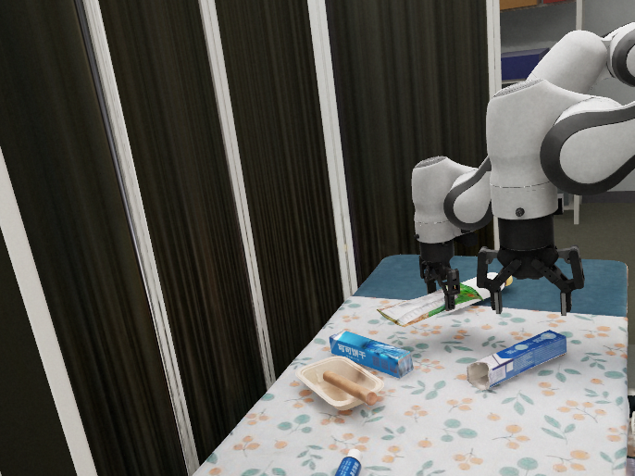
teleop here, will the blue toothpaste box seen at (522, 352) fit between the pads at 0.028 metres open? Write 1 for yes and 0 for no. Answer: 0
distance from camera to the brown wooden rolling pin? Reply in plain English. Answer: Seen from the camera, the brown wooden rolling pin lies at a depth of 1.34 metres.
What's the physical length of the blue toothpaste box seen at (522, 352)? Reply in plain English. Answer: The real-world length of the blue toothpaste box seen at (522, 352) comes to approximately 0.23 metres.
